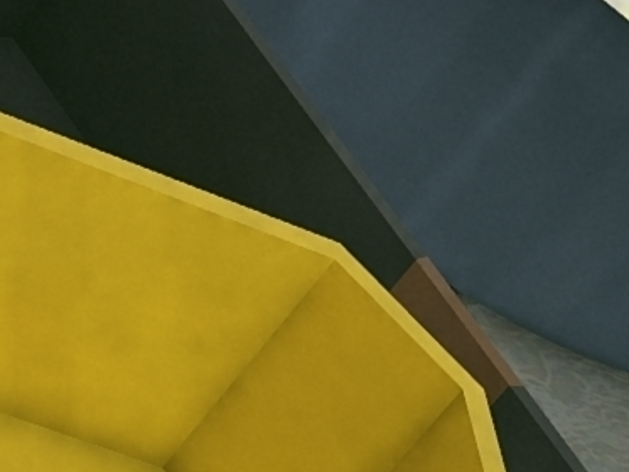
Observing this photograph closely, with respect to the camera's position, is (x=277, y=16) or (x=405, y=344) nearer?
(x=405, y=344)

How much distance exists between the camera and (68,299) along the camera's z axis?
341 mm

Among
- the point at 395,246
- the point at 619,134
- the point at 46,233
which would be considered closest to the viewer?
the point at 46,233

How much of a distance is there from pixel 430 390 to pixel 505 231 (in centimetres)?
31.2

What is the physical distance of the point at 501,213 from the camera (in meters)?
0.650

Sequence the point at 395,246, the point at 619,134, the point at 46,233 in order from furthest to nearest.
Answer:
the point at 619,134, the point at 395,246, the point at 46,233

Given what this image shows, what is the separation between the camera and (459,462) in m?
0.336

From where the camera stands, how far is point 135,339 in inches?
13.61

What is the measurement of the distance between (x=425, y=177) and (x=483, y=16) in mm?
35

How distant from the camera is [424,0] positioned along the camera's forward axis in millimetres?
636

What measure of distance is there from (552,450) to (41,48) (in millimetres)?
101

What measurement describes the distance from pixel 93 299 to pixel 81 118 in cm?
15.9

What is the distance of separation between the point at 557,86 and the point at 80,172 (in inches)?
12.18

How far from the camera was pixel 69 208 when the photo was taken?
0.333 metres

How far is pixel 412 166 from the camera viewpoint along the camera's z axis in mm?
651

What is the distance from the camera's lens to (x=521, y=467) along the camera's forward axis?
45.2 centimetres

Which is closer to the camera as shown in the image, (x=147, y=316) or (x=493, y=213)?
(x=147, y=316)

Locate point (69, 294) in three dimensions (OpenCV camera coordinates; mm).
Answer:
(-23, 5, 340)

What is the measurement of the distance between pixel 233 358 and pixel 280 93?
0.130 metres

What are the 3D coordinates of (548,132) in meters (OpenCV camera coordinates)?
(0.041, -0.018, 0.638)

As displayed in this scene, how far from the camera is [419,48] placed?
0.640 meters

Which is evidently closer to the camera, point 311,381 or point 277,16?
point 311,381

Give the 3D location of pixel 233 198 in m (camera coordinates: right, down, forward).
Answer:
(-0.011, -0.005, 0.481)
